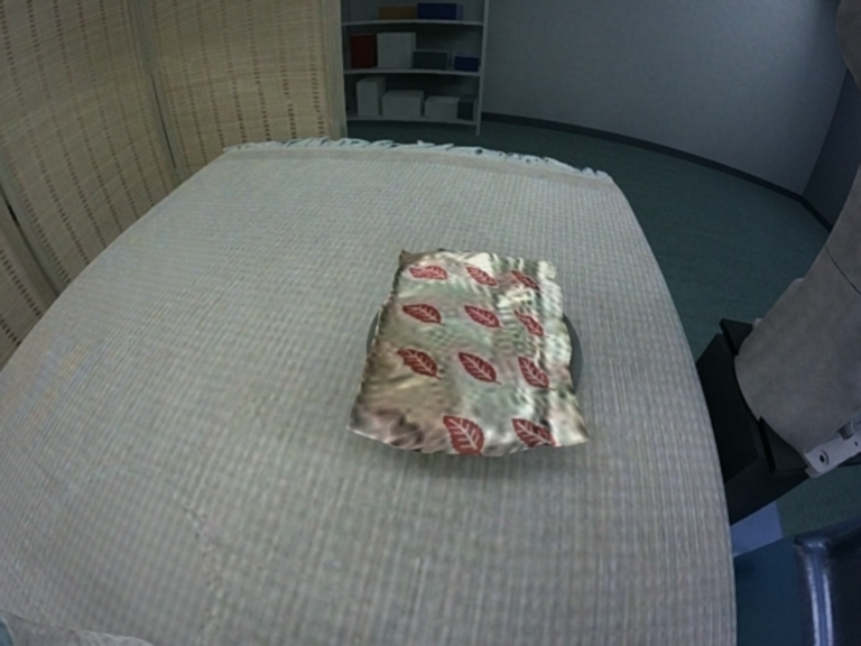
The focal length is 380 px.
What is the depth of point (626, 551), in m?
0.18
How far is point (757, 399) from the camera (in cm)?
23.8
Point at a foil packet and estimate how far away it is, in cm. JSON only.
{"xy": [485, 383], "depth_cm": 19.3}
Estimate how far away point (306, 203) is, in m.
0.45
